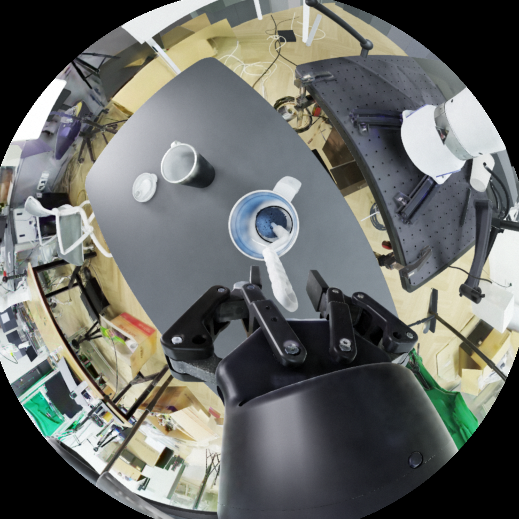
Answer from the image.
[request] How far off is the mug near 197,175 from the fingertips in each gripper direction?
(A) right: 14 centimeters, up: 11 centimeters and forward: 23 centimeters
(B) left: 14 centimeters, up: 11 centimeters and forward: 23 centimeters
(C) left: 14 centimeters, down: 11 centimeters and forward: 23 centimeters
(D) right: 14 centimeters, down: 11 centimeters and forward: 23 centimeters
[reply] (B) left: 14 centimeters, up: 11 centimeters and forward: 23 centimeters
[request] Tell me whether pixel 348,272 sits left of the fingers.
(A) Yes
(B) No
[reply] (B) No
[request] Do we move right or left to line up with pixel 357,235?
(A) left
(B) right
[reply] (B) right
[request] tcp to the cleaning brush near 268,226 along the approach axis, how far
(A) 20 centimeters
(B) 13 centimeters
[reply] (A) 20 centimeters
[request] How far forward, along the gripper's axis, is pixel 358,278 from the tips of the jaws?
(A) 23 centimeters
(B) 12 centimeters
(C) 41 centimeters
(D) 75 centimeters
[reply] (A) 23 centimeters
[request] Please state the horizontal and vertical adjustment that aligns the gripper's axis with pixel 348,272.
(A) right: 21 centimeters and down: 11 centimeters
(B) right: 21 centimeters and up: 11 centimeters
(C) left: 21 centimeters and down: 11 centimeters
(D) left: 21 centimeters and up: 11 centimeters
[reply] (A) right: 21 centimeters and down: 11 centimeters
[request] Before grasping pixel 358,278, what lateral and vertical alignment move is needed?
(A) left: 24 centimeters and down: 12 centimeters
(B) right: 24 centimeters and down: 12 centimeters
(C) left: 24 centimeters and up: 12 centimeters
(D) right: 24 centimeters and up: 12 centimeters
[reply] (B) right: 24 centimeters and down: 12 centimeters
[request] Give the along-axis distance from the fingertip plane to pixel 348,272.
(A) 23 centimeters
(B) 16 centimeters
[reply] (A) 23 centimeters
